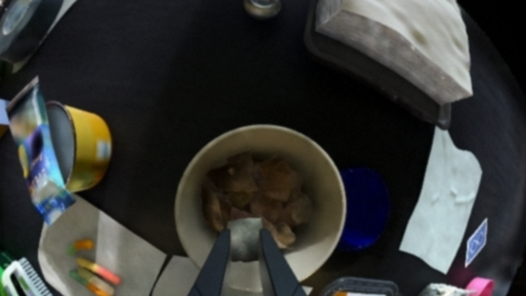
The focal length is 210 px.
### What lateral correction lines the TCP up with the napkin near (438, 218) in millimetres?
Right by 271 mm.

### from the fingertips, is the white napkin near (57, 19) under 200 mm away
No.

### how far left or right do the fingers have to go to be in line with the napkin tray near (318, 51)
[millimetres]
Right by 66 mm.

